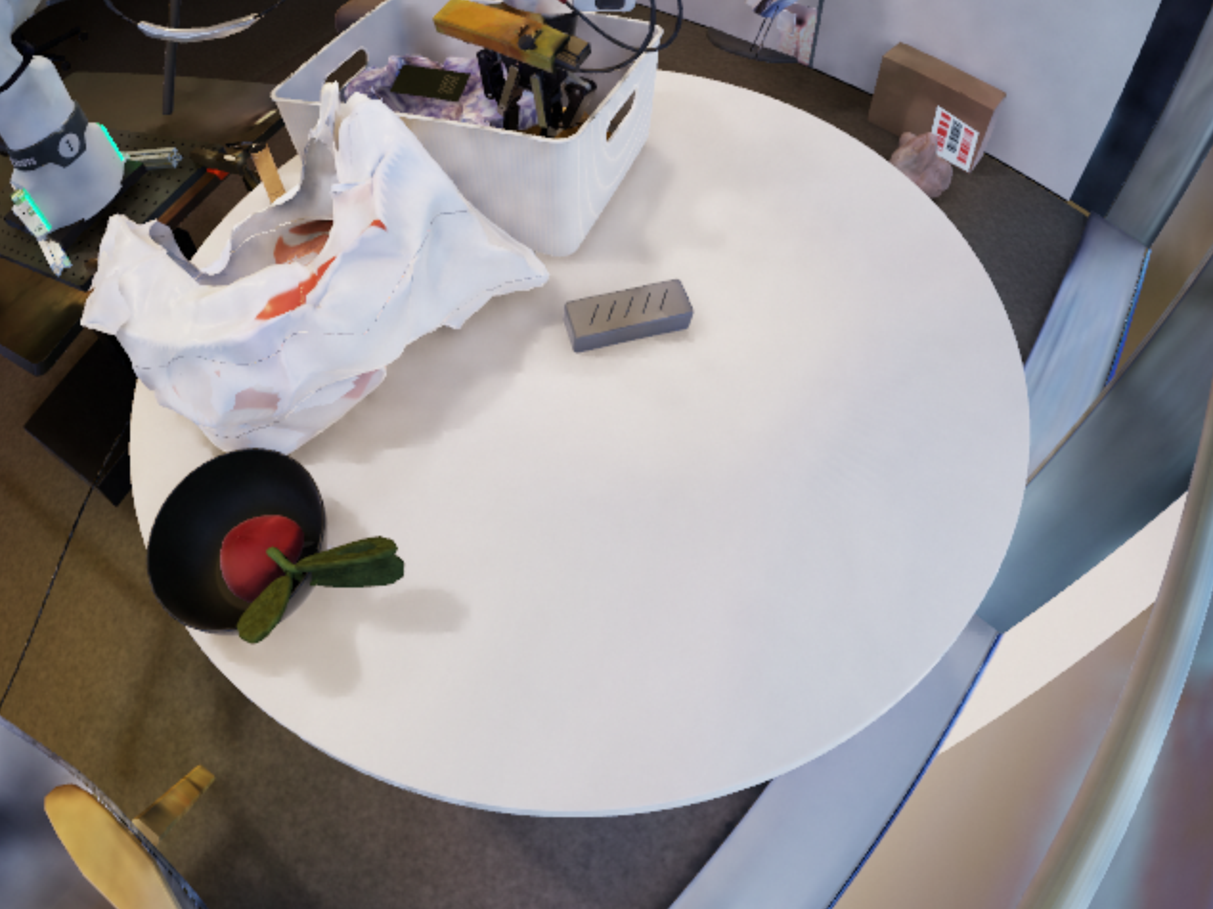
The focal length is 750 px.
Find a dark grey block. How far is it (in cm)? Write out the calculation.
Pixel: (607, 318)
Opposite edges: (566, 328), (690, 301)
Apparent span = √((690 − 566)² + (328 − 301)²) = 127 px
Actual span ≈ 12.7 cm
Distance = focal length × actual span / apparent span = 750 × 12.7 / 127 = 75.0 cm
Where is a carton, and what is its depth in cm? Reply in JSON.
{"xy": [915, 108], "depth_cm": 190.2}
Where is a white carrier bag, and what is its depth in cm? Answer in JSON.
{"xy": [381, 259], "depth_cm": 59.5}
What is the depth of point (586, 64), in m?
0.855
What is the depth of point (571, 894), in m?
1.143
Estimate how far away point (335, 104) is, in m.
0.599
